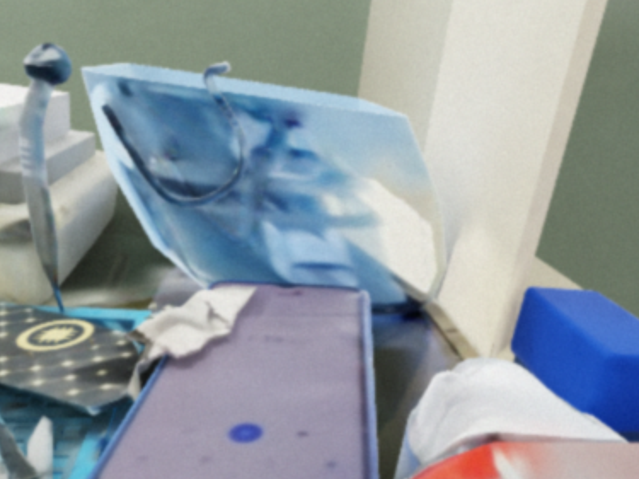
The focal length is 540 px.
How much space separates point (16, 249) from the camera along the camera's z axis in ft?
0.883

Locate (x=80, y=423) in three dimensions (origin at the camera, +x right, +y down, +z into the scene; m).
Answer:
(-0.088, 0.069, 0.204)

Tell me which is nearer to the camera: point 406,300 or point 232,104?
point 232,104

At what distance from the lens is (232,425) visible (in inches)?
6.70

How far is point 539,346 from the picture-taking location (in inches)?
10.25

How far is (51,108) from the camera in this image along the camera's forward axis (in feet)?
1.180

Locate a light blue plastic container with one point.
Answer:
(237, 155)

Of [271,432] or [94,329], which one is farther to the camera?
[94,329]

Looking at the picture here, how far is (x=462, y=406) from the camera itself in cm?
15.0

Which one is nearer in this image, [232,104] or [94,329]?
[94,329]

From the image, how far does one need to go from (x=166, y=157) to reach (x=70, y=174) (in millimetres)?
111

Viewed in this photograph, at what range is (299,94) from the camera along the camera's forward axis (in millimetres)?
416

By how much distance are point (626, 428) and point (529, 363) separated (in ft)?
0.184

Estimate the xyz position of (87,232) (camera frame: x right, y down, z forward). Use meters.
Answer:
(-0.148, -0.003, 0.365)

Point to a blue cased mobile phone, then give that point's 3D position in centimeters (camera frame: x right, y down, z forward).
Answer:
(264, 384), at (-1.9, 5.3, 19.3)

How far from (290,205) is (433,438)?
0.556ft

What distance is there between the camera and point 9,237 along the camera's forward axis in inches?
10.23

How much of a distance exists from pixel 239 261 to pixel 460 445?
0.203 metres

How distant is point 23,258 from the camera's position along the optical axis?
272mm

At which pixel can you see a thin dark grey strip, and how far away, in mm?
(24, 469), 166 mm
